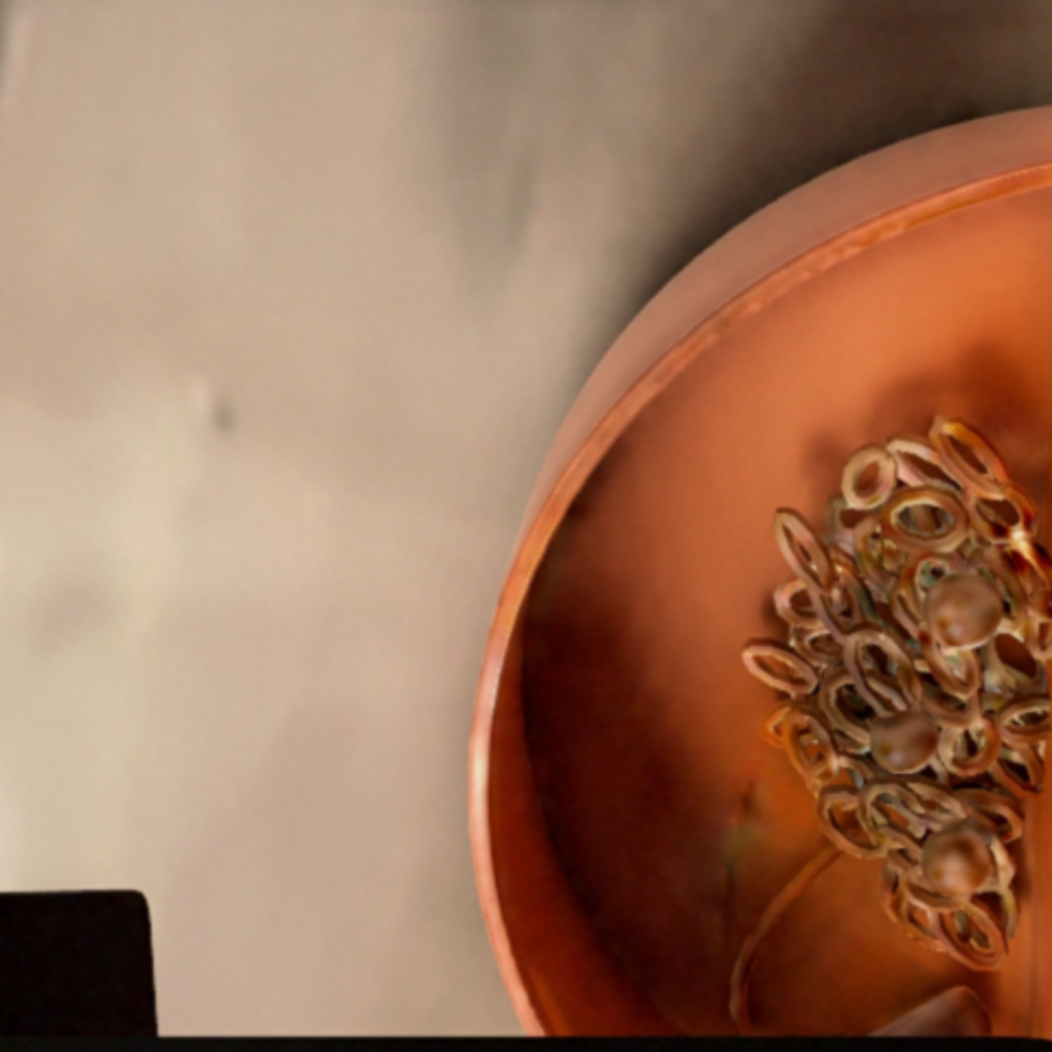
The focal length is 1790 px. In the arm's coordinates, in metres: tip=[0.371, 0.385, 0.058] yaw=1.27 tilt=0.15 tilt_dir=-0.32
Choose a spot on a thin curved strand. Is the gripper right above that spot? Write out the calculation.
Thin curved strand: at (776, 912)
Where the gripper would land: (760, 702)
Error right in the picture ≈ 0.002 m
Error up in the picture ≈ -0.019 m
Picture right, in the arm's axes = (cos(yaw), sin(yaw)) = (cos(1.27), sin(1.27)) = (0.296, 0.955)
Picture up, in the arm's axes = (-sin(yaw), cos(yaw)) = (-0.955, 0.296)
Move = error right × picture right + error up × picture up = 0.002 × (0.296, 0.955) + (-0.019) × (-0.955, 0.296) = (0.019, -0.004) m
Goal = tip + move = (0.371, 0.385) + (0.019, -0.004) = (0.390, 0.381) m
Length of the move = √(0.019² + (-0.004)²) = 0.019 m
Lined up (within 0.02 m)? 0.019 < 0.02, so yes
